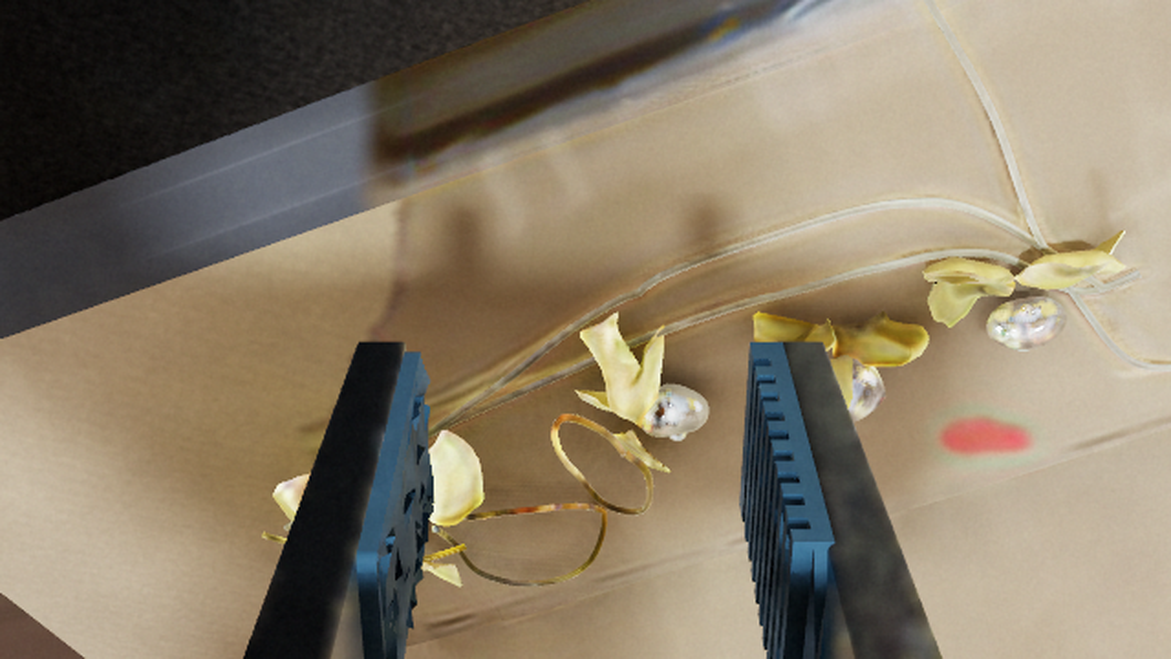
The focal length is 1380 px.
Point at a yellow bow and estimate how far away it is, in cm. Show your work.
Location: (632, 396)
Endpoints: (622, 417), (664, 336)
Span in pixels = √((664 - 622)² + (417 - 336)²) = 91 px
True span ≈ 2.3 cm
Depth = focal length · true span / span in pixels = 1380 · 2.3 / 91 = 34.9 cm
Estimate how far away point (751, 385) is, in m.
0.167
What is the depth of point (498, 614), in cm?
44.1
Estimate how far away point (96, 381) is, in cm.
34.0
